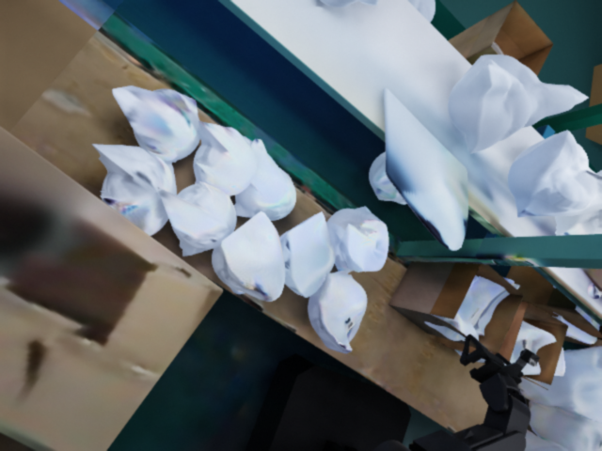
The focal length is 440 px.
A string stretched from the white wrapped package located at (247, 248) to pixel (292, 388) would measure 0.974 metres.
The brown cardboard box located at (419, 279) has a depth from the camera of 1.287 metres.
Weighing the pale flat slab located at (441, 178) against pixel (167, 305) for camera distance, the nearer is pixel (167, 305).
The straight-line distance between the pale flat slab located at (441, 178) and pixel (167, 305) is 0.597 metres.
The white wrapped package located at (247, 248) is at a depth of 0.972 metres.
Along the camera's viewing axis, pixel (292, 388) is 1.737 metres out.
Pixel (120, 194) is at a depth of 0.893 metres.
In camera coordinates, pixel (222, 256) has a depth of 1.013 metres.
